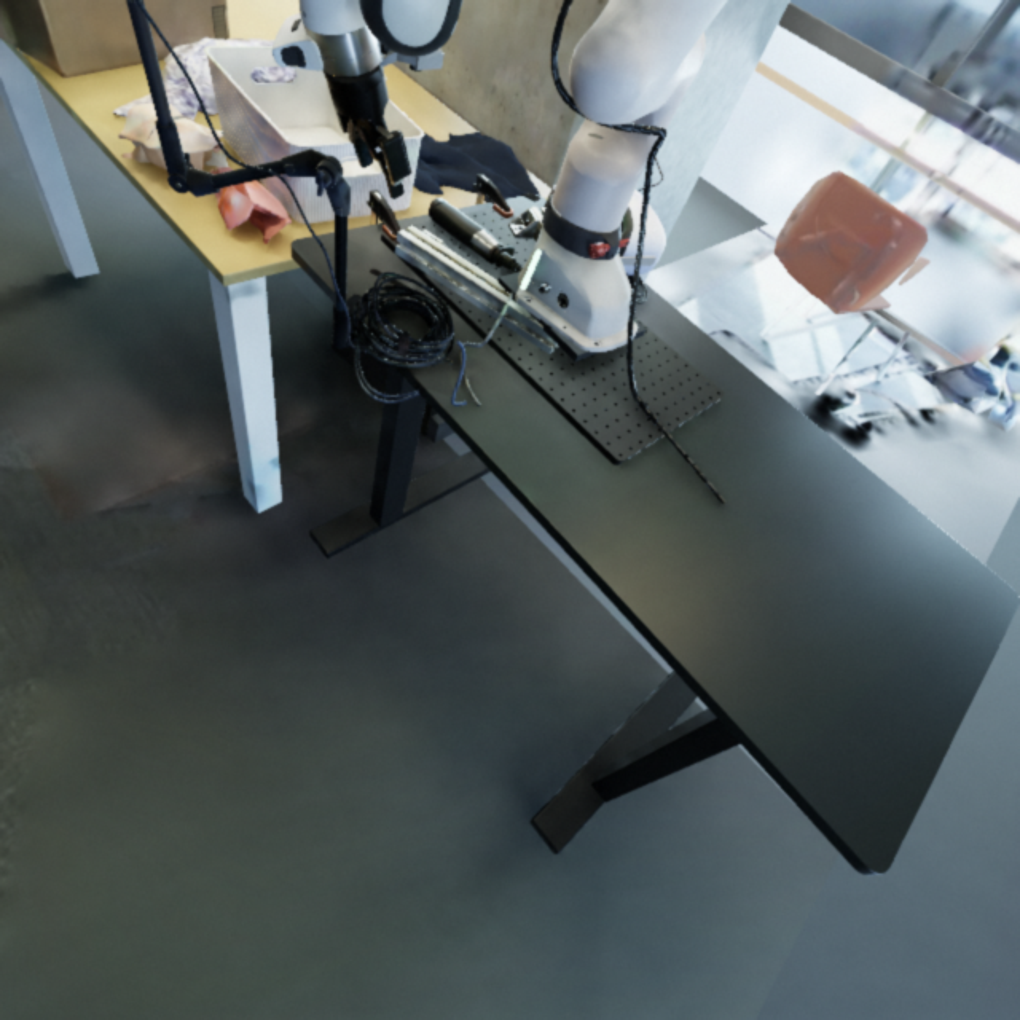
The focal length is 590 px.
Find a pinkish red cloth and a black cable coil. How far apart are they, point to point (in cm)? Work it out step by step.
Pinkish red cloth: at (249, 204), depth ≈ 106.1 cm
Black cable coil: at (421, 354), depth ≈ 87.4 cm
Gap across the image ≈ 46.7 cm
Depth gap = 106.1 − 87.4 = 18.7 cm
Straight-line distance = √(gap across the image² + depth gap²) = √(46.7² + 18.7²) = 50.3 cm
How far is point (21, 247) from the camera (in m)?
2.020
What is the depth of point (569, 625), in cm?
173.5
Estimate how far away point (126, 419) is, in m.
1.742
